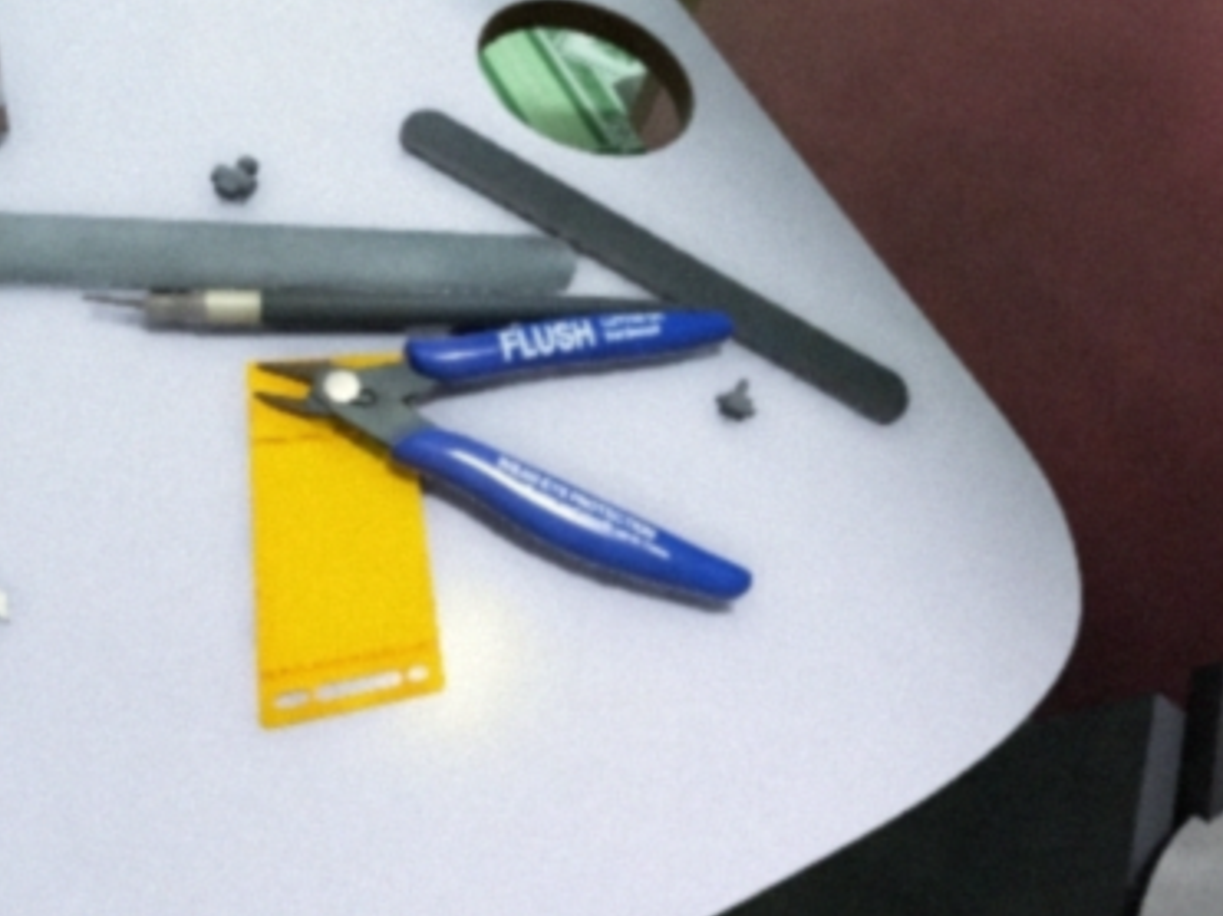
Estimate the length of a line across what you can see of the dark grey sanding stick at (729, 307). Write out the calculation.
True size ≈ 17.8 cm
Edges: (405, 121), (906, 409)
Size in the image = √((906 − 405)² + (409 − 121)²) = 578 px
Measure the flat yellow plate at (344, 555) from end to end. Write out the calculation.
True size ≈ 6.5 cm
Edges: (341, 421), (351, 711)
Size in the image = √((351 − 341)² + (711 − 421)²) = 290 px
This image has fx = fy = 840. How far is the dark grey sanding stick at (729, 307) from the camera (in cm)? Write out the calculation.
Distance = focal length × true size / size in the image = 840 × 17.8 / 578 = 25.9 cm
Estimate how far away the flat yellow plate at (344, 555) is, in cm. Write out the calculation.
Distance = focal length × true size / size in the image = 840 × 6.5 / 290 = 18.8 cm
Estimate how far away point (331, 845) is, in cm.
16.2
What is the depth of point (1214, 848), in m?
0.204
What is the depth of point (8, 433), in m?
0.182
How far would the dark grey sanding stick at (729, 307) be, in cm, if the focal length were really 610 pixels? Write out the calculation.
Distance = focal length × true size / size in the image = 610 × 17.8 / 578 = 18.8 cm
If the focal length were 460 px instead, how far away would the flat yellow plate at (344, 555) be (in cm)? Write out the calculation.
Distance = focal length × true size / size in the image = 460 × 6.5 / 290 = 10.3 cm
